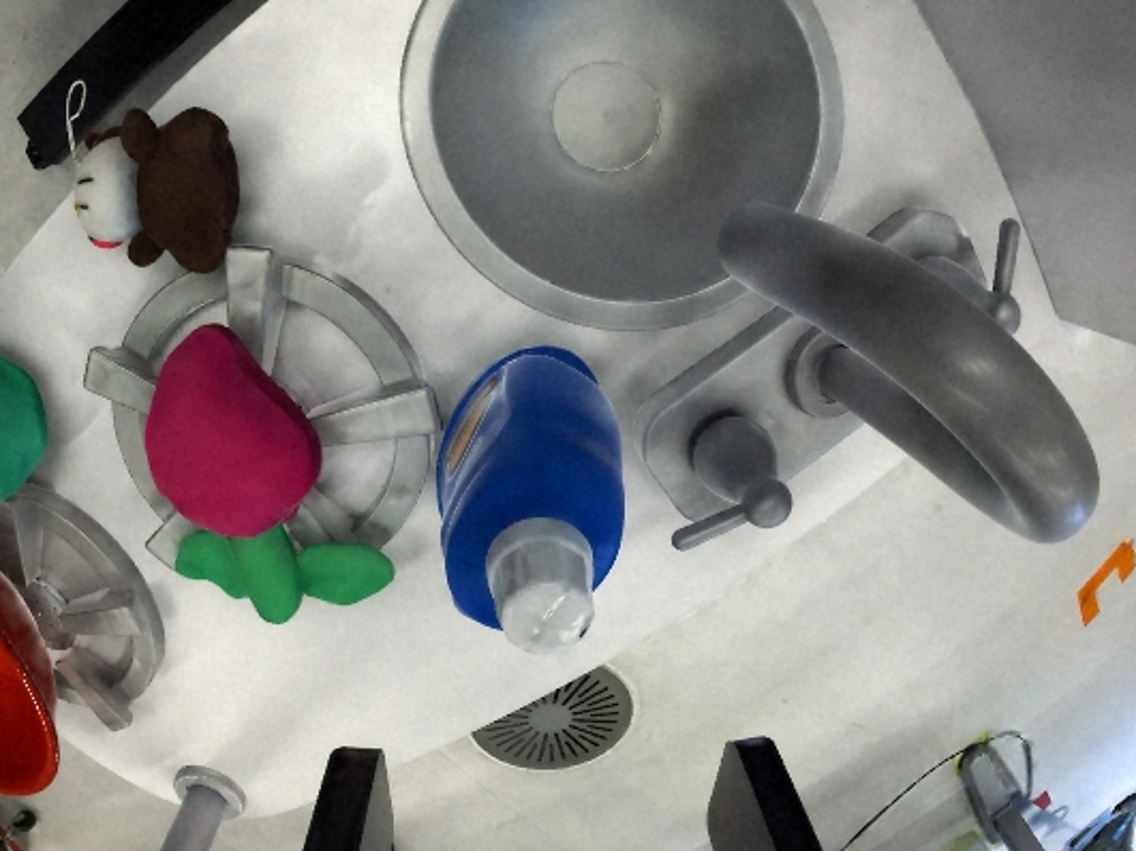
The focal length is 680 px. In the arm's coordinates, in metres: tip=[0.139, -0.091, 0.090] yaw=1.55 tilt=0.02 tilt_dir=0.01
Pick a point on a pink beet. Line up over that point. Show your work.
Pink beet: pixel (253, 458)
Where the gripper would land: (539, 619)
Offset right in the image ≈ -0.083 m
Offset up in the image ≈ 0.003 m
Image right, in the arm's axes = (cos(yaw), sin(yaw)) = (cos(1.55), sin(1.55)) = (0.021, 1.000)
Image up, in the arm's axes = (-sin(yaw), cos(yaw)) = (-1.000, 0.021)
Move = offset right · image right + offset up · image up = -0.083 · (0.021, 1.000) + 0.003 · (-1.000, 0.021) = (-0.005, -0.083) m
New position = tip + move = (0.139, -0.091) + (-0.005, -0.083) = (0.134, -0.174) m
Length of the move = √((-0.005)² + (-0.083)²) = 0.083 m
Already lined up (within 0.02 m)? 0.083 ≥ 0.02, so no
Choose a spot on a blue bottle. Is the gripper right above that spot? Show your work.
Blue bottle: pixel (570, 458)
Where the gripper would land: (539, 619)
Offset right in the image ≈ 0.009 m
Offset up in the image ≈ 0.020 m
Image right, in the arm's axes = (cos(yaw), sin(yaw)) = (cos(1.55), sin(1.55)) = (0.021, 1.000)
Image up, in the arm's axes = (-sin(yaw), cos(yaw)) = (-1.000, 0.021)
Move = offset right · image right + offset up · image up = 0.009 · (0.021, 1.000) + 0.020 · (-1.000, 0.021) = (-0.020, 0.009) m
New position = tip + move = (0.139, -0.091) + (-0.020, 0.009) = (0.119, -0.082) m
Length of the move = √((-0.020)² + 0.009²) = 0.022 m
Lined up (within 0.02 m)? 0.022 ≥ 0.02, so no
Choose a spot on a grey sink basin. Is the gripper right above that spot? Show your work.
Grey sink basin: pixel (642, 131)
Where the gripper would land: (539, 619)
Offset right in the image ≈ 0.056 m
Offset up in the image ≈ 0.107 m
Image right, in the arm's axes = (cos(yaw), sin(yaw)) = (cos(1.55), sin(1.55)) = (0.021, 1.000)
Image up, in the arm's axes = (-sin(yaw), cos(yaw)) = (-1.000, 0.021)
Move = offset right · image right + offset up · image up = 0.056 · (0.021, 1.000) + 0.107 · (-1.000, 0.021) = (-0.106, 0.058) m
New position = tip + move = (0.139, -0.091) + (-0.106, 0.058) = (0.033, -0.033) m
Length of the move = √((-0.106)² + 0.058²) = 0.121 m
Lined up (within 0.02 m)? 0.121 ≥ 0.02, so no
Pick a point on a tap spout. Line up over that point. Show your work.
Tap spout: pixel (1017, 415)
Where the gripper would land: (539, 619)
Offset right in the image ≈ 0.071 m
Offset up in the image ≈ 0.054 m
Image right, in the arm's axes = (cos(yaw), sin(yaw)) = (cos(1.55), sin(1.55)) = (0.021, 1.000)
Image up, in the arm's axes = (-sin(yaw), cos(yaw)) = (-1.000, 0.021)
Move = offset right · image right + offset up · image up = 0.071 · (0.021, 1.000) + 0.054 · (-1.000, 0.021) = (-0.053, 0.072) m
New position = tip + move = (0.139, -0.091) + (-0.053, 0.072) = (0.086, -0.019) m
Length of the move = √((-0.053)² + 0.072²) = 0.089 m
Already lined up (within 0.02 m)? 0.089 ≥ 0.02, so no
